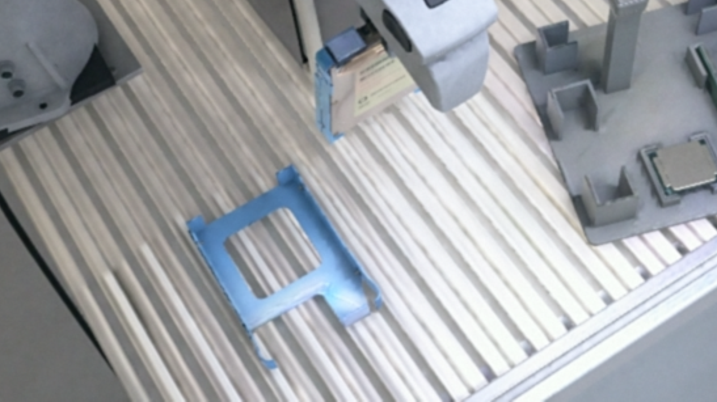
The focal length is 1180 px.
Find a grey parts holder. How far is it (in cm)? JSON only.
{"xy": [631, 102], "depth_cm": 107.6}
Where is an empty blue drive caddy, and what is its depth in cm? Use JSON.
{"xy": [337, 288], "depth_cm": 101.6}
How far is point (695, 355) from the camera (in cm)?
119.8
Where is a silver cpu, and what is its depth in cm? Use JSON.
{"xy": [684, 176], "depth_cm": 101.7}
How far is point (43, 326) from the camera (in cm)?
195.0
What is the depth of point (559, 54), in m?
1.078
